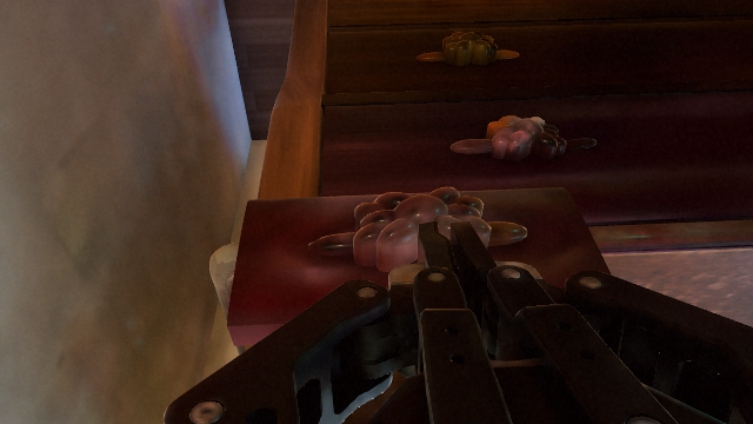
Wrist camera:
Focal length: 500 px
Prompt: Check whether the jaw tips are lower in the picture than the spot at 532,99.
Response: Yep

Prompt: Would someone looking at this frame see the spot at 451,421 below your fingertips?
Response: Yep

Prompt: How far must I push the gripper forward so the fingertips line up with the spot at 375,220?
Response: Approximately 0.063m

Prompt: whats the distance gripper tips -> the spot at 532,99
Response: Approximately 0.387m

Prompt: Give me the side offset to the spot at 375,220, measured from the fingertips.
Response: Left 0.021m

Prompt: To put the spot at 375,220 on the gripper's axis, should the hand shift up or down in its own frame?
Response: Down

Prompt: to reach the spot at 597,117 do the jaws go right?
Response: Yep

